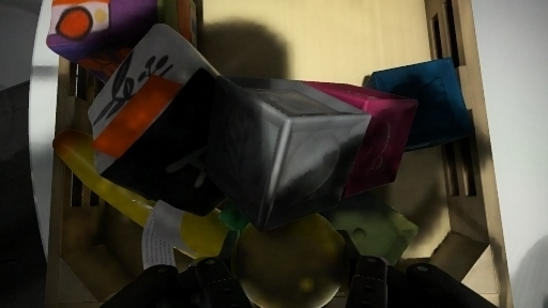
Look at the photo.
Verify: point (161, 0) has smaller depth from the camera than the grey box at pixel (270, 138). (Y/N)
N
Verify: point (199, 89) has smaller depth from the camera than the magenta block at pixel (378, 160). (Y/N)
Y
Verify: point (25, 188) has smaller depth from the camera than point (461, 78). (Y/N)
N
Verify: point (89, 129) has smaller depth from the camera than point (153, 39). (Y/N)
N
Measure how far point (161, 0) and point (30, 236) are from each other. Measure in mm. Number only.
1200
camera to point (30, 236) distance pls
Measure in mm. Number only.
1039
